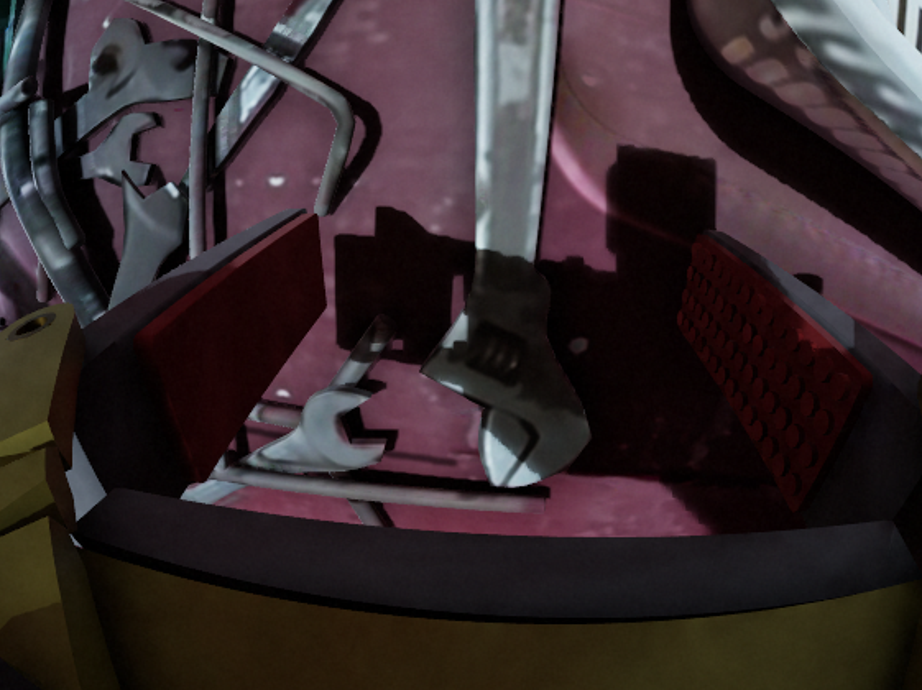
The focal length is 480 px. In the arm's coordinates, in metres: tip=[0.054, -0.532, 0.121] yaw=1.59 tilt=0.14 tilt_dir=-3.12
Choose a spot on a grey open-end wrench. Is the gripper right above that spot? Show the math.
Grey open-end wrench: pixel (299, 452)
Spot straight below the gripper: (502, 238)
Error right in the image ≈ -0.063 m
Error up in the image ≈ -0.069 m
Image right, in the arm's axes = (cos(yaw), sin(yaw)) = (cos(1.59), sin(1.59)) = (-0.019, 1.000)
Image up, in the arm's axes = (-sin(yaw), cos(yaw)) = (-1.000, -0.019)
Move = error right · image right + error up · image up = -0.063 · (-0.019, 1.000) + (-0.069) · (-1.000, -0.019) = (0.070, -0.062) m
Target = tip + move = (0.054, -0.532) + (0.070, -0.062) = (0.124, -0.594) m
Length of the move = √(0.070² + (-0.062)²) = 0.094 m
Lined up (within 0.02 m)? 0.094 ≥ 0.02, so no
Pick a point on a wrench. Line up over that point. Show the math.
Wrench: pixel (115, 81)
Spot straight below the gripper: (502, 238)
Error right in the image ≈ -0.127 m
Error up in the image ≈ 0.060 m
Image right, in the arm's axes = (cos(yaw), sin(yaw)) = (cos(1.59), sin(1.59)) = (-0.019, 1.000)
Image up, in the arm's axes = (-sin(yaw), cos(yaw)) = (-1.000, -0.019)
Move = error right · image right + error up · image up = -0.127 · (-0.019, 1.000) + 0.060 · (-1.000, -0.019) = (-0.058, -0.128) m
Target = tip + move = (0.054, -0.532) + (-0.058, -0.128) = (-0.004, -0.660) m
Length of the move = √((-0.058)² + (-0.128)²) = 0.141 m
Lined up already (within 0.02 m)? 0.141 ≥ 0.02, so no
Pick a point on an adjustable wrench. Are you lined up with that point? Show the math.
Adjustable wrench: pixel (541, 413)
Spot straight below the gripper: (502, 238)
Error right in the image ≈ 0.015 m
Error up in the image ≈ -0.051 m
Image right, in the arm's axes = (cos(yaw), sin(yaw)) = (cos(1.59), sin(1.59)) = (-0.019, 1.000)
Image up, in the arm's axes = (-sin(yaw), cos(yaw)) = (-1.000, -0.019)
Move = error right · image right + error up · image up = 0.015 · (-0.019, 1.000) + (-0.051) · (-1.000, -0.019) = (0.051, 0.016) m
Target = tip + move = (0.054, -0.532) + (0.051, 0.016) = (0.105, -0.516) m
Length of the move = √(0.051² + 0.016²) = 0.053 m
Lined up (within 0.02 m)? 0.053 ≥ 0.02, so no
